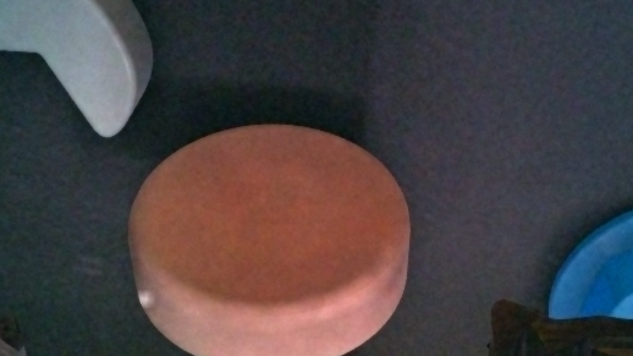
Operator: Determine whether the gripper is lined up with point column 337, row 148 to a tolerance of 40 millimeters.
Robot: yes
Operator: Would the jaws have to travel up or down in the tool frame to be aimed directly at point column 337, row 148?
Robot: up
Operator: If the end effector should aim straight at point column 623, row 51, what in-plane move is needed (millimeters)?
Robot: 45 millimeters to the right, 25 millimeters up
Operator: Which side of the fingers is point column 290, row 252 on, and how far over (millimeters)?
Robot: 3 millimeters to the right
